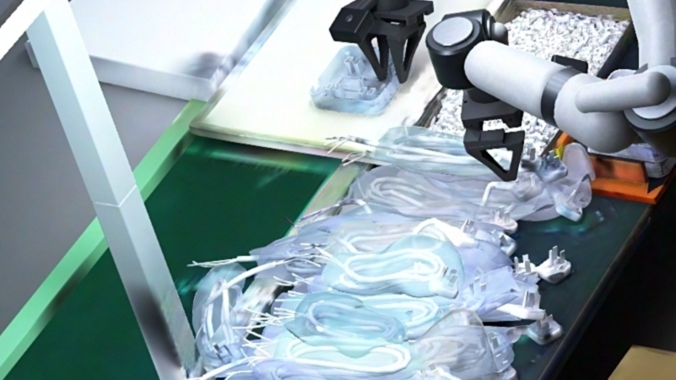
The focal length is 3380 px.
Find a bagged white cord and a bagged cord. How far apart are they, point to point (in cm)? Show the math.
Bagged white cord: at (406, 146), depth ~ 407.8 cm
Bagged cord: at (351, 274), depth ~ 392.3 cm
Offset in the image plane ~ 16.1 cm
Depth offset = 407.8 - 392.3 = 15.5 cm
Straight-line distance = sqrt(offset in the image plane**2 + depth offset**2) = sqrt(16.1**2 + 15.5**2) = 22.3 cm
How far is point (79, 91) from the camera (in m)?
3.719
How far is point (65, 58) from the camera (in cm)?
369.0
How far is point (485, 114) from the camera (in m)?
3.749
